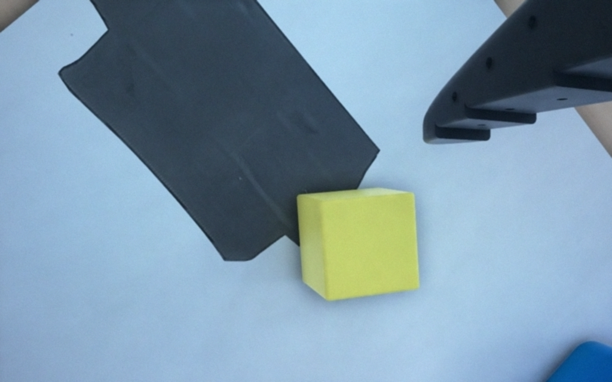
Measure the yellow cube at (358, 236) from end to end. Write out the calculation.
Real span ≈ 2.9 cm
Edges: (355, 189), (362, 296)
Apparent span = √((362 − 355)² + (296 − 189)²) = 107 px
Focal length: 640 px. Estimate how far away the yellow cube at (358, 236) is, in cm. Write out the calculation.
Distance = focal length × real span / apparent span = 640 × 2.9 / 107 = 17.3 cm
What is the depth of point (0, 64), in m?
0.159
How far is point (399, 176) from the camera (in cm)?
18.6
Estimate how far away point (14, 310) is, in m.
0.163
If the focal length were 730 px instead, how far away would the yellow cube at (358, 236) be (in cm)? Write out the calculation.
Distance = focal length × real span / apparent span = 730 × 2.9 / 107 = 19.8 cm
